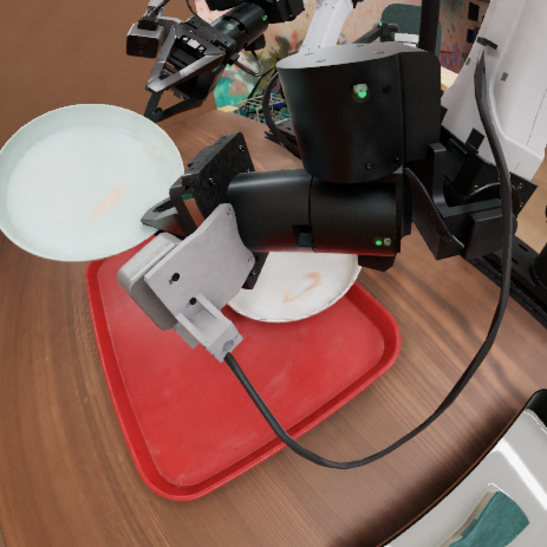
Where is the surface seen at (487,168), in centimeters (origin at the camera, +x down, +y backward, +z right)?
(-5.7, -12.1, 10.9)

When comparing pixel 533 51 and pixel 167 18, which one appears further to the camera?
pixel 167 18

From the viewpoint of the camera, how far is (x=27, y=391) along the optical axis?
302 millimetres

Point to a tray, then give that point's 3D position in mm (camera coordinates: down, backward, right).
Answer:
(533,456), at (176, -172, 252)

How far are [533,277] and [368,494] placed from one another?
31.1 cm

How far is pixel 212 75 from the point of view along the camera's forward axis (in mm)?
286

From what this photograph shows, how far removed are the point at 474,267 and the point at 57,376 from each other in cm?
58.8

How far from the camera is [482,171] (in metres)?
0.123

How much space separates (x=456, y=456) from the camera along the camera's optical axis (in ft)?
0.665

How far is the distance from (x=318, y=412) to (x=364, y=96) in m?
0.245

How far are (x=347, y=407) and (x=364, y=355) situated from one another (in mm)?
58

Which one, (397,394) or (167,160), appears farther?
(167,160)

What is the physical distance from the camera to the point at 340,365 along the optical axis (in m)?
0.284

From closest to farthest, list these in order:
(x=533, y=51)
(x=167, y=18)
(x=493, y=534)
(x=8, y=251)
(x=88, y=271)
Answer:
1. (x=533, y=51)
2. (x=493, y=534)
3. (x=167, y=18)
4. (x=88, y=271)
5. (x=8, y=251)

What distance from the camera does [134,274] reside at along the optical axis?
0.146 meters

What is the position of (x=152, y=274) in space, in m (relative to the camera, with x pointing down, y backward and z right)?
(0.000, -0.141, -0.060)

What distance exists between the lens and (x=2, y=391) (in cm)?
30.4

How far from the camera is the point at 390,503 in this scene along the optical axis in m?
0.188
